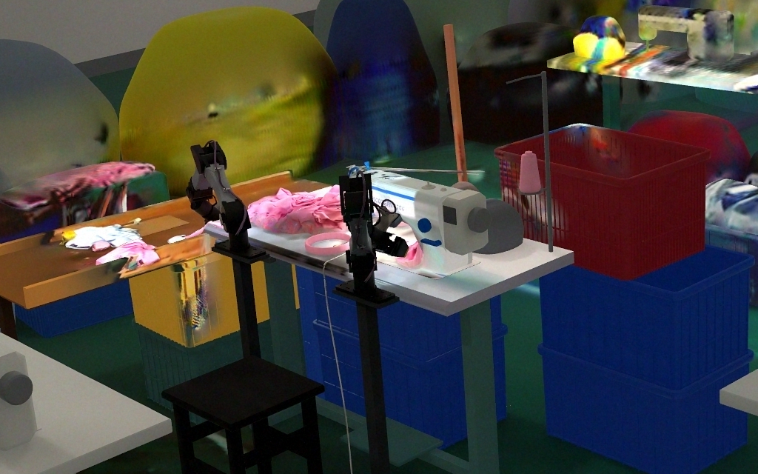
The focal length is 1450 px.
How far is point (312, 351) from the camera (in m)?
5.31
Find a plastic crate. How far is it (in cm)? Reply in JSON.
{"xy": [685, 324], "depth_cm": 443.8}
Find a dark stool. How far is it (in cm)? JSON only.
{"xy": [260, 392], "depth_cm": 440.8}
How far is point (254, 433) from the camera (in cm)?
471.4
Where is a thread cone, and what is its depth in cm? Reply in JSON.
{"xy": [527, 169], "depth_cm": 437.5}
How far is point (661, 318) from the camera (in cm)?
444.3
